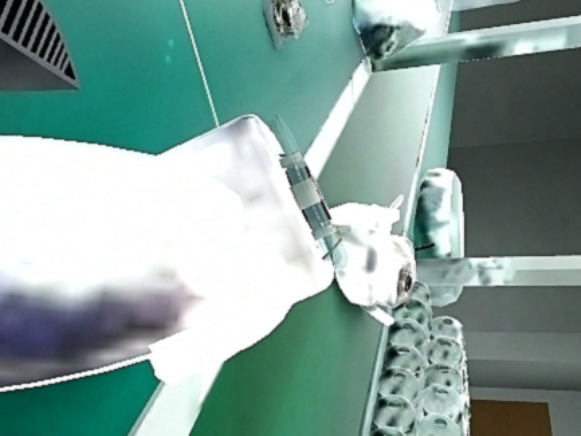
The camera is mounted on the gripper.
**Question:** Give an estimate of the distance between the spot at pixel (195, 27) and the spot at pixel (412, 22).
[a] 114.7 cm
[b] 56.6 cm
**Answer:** b

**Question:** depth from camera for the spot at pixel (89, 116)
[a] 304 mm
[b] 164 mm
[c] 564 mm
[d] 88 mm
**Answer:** a

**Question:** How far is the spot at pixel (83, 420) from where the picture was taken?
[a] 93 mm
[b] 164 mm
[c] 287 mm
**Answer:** c

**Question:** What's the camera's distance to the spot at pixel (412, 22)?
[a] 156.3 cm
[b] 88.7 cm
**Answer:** b

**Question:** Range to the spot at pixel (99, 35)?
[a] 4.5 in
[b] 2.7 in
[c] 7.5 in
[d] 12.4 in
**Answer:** d

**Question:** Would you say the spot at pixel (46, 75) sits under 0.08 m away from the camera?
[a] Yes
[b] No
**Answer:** b

